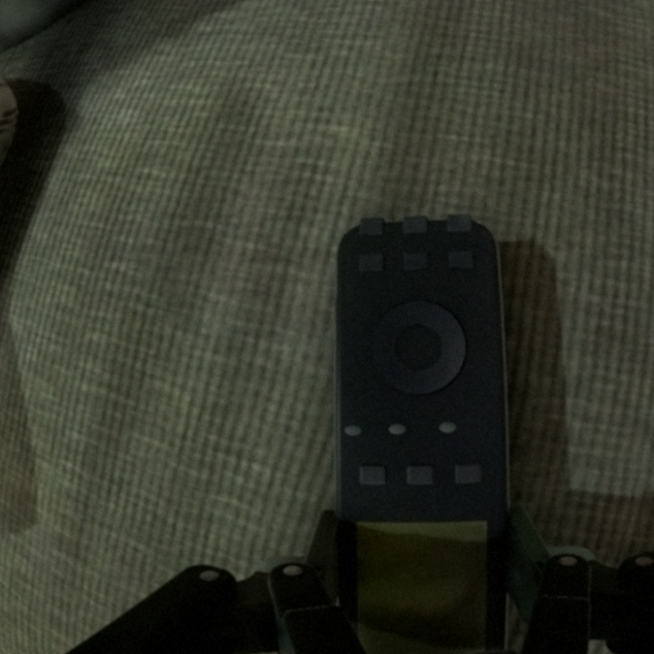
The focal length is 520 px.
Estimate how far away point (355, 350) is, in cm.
15.4
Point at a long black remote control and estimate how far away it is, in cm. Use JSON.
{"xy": [405, 387], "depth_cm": 14.9}
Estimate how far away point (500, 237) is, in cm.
19.6
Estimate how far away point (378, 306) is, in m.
0.157
